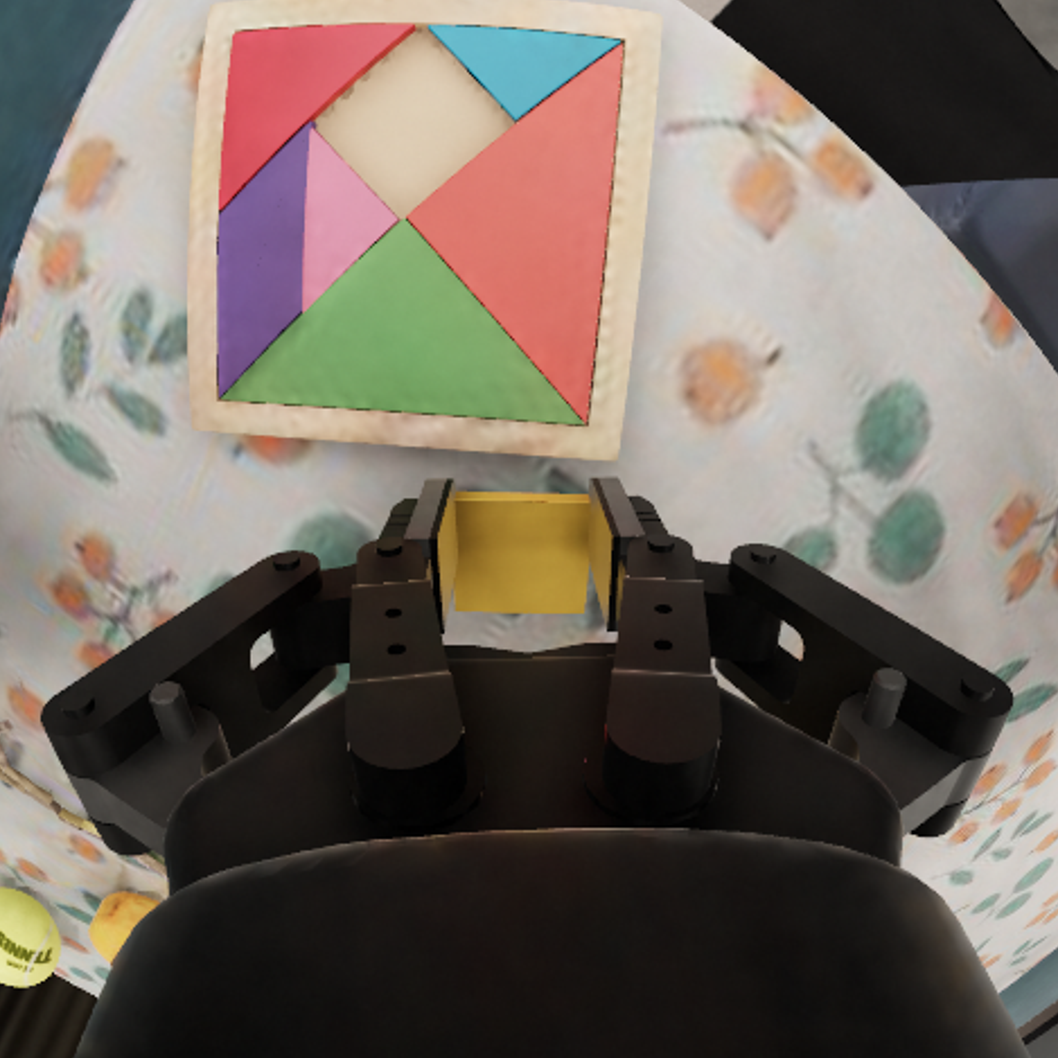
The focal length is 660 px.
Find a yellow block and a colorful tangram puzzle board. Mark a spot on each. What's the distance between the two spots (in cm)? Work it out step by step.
Yellow block: at (497, 576), depth ≈ 16.8 cm
Colorful tangram puzzle board: at (427, 91), depth ≈ 14.8 cm
Offset across the image ≈ 12.5 cm
Depth offset = 16.8 - 14.8 = 2.0 cm
Straight-line distance = √(offset across the image² + depth offset²) = √(12.5² + 2.0²) = 12.7 cm
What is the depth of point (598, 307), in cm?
16.7
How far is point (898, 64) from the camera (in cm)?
21.6
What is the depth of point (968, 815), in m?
0.248
